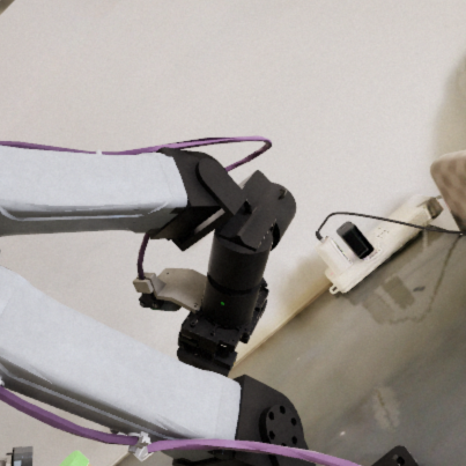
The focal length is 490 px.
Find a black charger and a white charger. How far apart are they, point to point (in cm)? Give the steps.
Black charger: at (348, 230), depth ≈ 75.9 cm
White charger: at (333, 260), depth ≈ 77.8 cm
Gap in the image plane ≈ 5.1 cm
Depth gap = 77.8 - 75.9 = 1.9 cm
Total distance = √(gap in the image plane² + depth gap²) = √(5.1² + 1.9²) = 5.4 cm
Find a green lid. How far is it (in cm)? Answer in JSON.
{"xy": [75, 461], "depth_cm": 65.0}
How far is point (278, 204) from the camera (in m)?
0.507
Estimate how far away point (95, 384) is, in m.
0.301
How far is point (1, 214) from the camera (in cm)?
31.1
